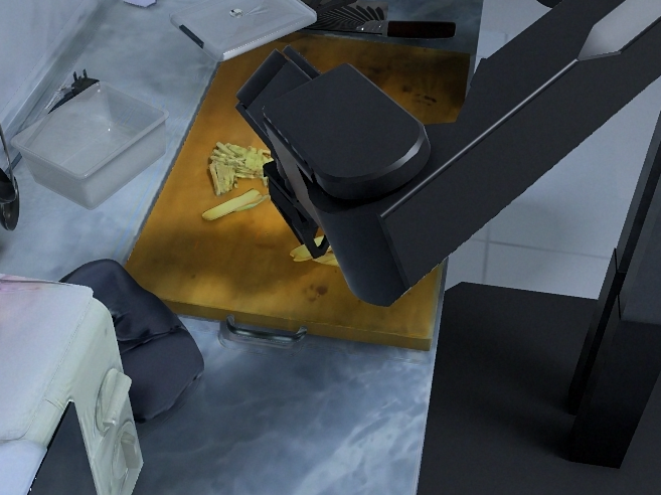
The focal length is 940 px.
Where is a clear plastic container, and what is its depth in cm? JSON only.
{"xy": [79, 143], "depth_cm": 124.1}
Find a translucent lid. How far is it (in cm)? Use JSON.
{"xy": [254, 20], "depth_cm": 131.2}
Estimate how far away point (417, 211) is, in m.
0.624
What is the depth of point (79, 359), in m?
0.685
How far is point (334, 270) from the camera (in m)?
1.075
